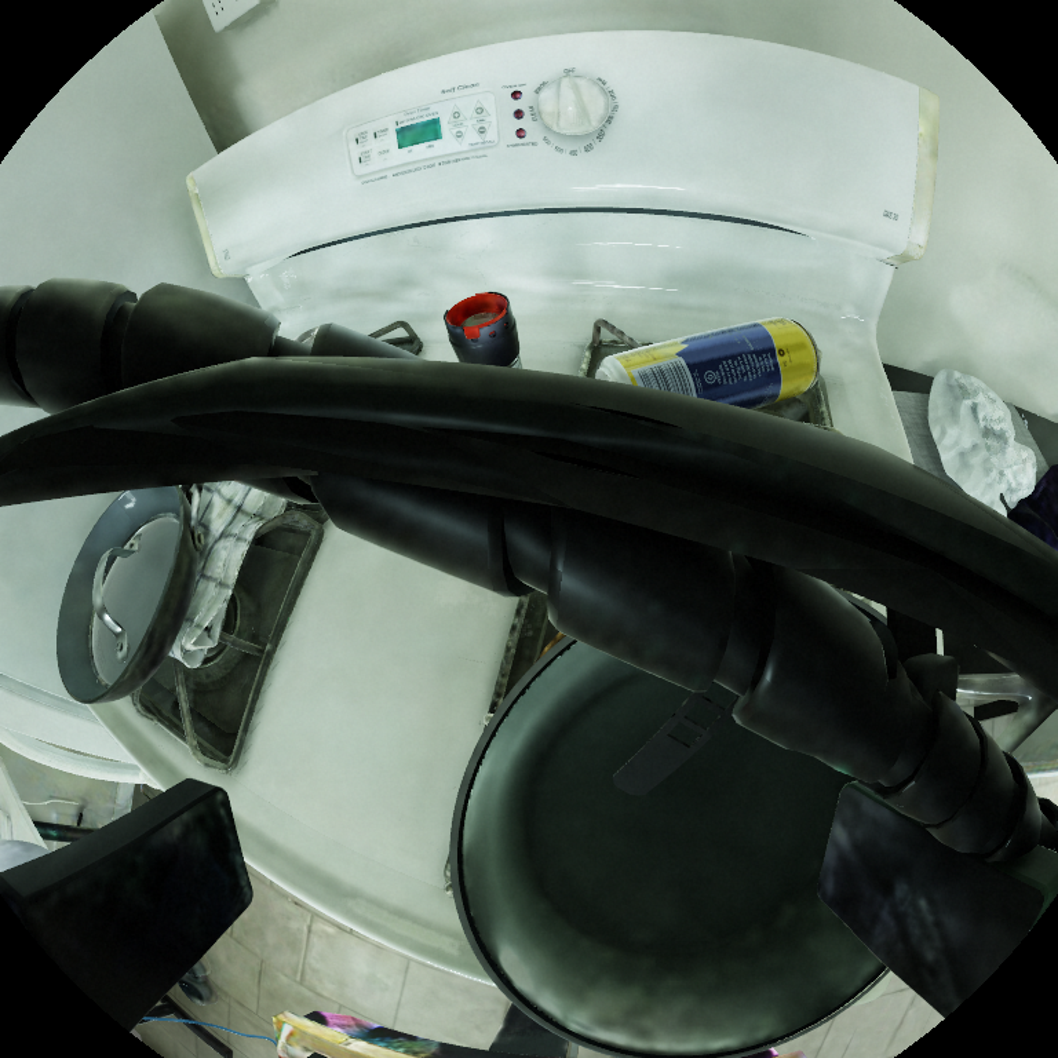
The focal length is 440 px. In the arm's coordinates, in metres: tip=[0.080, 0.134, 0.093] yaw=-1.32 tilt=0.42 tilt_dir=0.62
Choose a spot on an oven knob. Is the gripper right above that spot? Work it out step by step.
Oven knob: pixel (575, 99)
Spot straight below the gripper: (582, 782)
Error right in the picture ≈ 0.038 m
Error up in the picture ≈ 0.374 m
Picture right, in the arm's axes = (cos(yaw), sin(yaw)) = (cos(-1.32), sin(-1.32)) = (0.248, -0.969)
Picture up, in the arm's axes = (-sin(yaw), cos(yaw)) = (0.969, 0.248)
Move = error right · picture right + error up · picture up = 0.038 · (0.248, -0.969) + 0.374 · (0.969, 0.248) = (0.372, 0.056) m
New position = tip + move = (0.080, 0.134) + (0.372, 0.056) = (0.452, 0.190) m
Distance to move = √(0.372² + 0.056²) = 0.376 m
Lined up (within 0.02 m)? 0.376 ≥ 0.02, so no
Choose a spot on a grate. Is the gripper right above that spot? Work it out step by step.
Grate: pixel (316, 529)
Spot straight below the gripper: (582, 782)
Error right in the picture ≈ -0.201 m
Error up in the picture ≈ 0.171 m
Picture right, in the arm's axes = (cos(yaw), sin(yaw)) = (cos(-1.32), sin(-1.32)) = (0.248, -0.969)
Picture up, in the arm's axes = (-sin(yaw), cos(yaw)) = (0.969, 0.248)
Move = error right · picture right + error up · picture up = -0.201 · (0.248, -0.969) + 0.171 · (0.969, 0.248) = (0.116, 0.237) m
New position = tip + move = (0.080, 0.134) + (0.116, 0.237) = (0.196, 0.371) m
Distance to move = √(0.116² + 0.237²) = 0.264 m
Lined up (within 0.02 m)? 0.264 ≥ 0.02, so no
